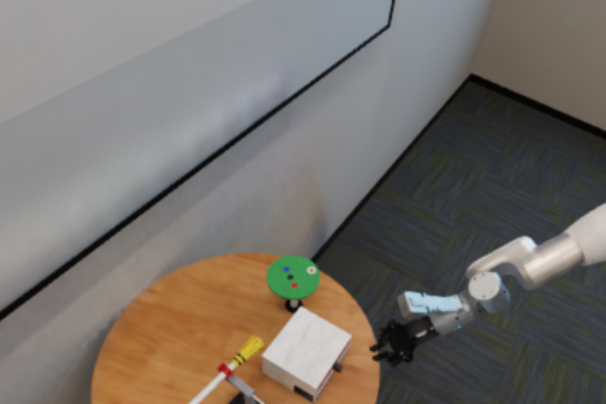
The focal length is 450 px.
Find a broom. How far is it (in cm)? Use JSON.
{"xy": [242, 356], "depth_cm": 79.1}
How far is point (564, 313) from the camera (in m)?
2.180
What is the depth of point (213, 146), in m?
0.986
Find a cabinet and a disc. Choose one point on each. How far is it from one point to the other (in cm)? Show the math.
Cabinet: pixel (295, 344), depth ≈ 93.0 cm
Disc: pixel (291, 281), depth ≈ 101.8 cm
Difference in the image plane ≈ 13.0 cm
Depth difference = 101.8 - 93.0 = 8.8 cm
Total distance = √(difference in the image plane² + depth difference²) = √(13.0² + 8.8²) = 15.7 cm
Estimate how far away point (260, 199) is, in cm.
136.0
